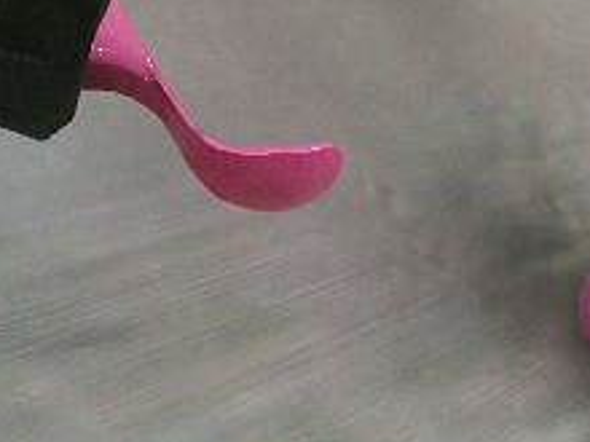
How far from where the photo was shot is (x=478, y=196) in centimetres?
49.6

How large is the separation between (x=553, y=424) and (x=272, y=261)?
5.36 inches

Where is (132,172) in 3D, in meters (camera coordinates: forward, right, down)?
(0.401, -0.063, -0.019)

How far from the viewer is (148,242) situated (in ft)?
1.246

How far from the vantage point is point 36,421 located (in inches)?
12.31

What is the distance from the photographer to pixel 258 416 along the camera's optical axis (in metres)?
0.348

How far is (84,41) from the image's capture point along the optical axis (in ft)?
0.865

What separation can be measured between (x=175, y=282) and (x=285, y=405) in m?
0.061

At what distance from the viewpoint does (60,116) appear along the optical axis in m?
0.292

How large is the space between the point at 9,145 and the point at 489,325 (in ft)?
0.692

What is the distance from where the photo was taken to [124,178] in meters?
0.397

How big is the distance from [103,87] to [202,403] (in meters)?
0.115

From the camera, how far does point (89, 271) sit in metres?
0.359

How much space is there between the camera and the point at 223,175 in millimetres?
285

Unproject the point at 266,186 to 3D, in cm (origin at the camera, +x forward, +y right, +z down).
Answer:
(29.6, -0.8, -1.0)

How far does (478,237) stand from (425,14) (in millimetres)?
188

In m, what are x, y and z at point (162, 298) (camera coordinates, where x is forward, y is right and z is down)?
(0.365, -0.047, 0.028)
